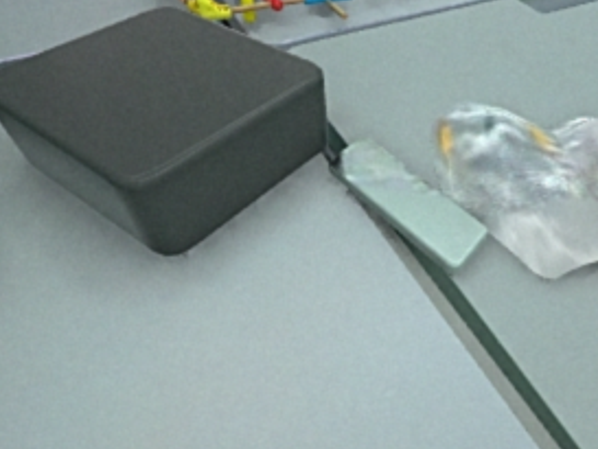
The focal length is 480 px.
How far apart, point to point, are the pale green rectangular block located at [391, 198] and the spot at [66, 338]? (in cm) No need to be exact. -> 15 centimetres
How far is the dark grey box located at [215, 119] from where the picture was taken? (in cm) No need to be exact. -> 23 centimetres
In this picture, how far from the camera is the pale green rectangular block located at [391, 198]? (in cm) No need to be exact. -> 24 centimetres
